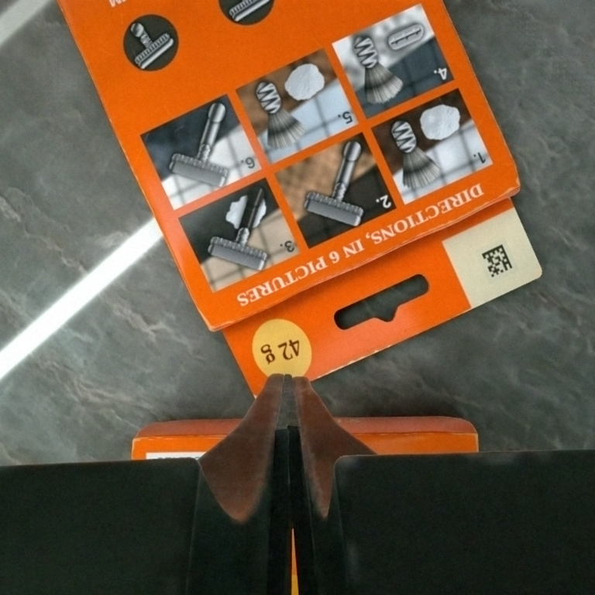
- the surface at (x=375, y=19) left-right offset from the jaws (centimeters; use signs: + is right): 2.6
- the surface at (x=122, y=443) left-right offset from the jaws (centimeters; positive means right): -5.5
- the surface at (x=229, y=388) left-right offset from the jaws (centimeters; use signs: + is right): -1.9
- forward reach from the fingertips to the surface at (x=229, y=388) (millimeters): 33
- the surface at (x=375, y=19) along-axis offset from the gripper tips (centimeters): 9.3
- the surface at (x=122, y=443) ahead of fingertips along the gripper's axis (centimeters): 2.1
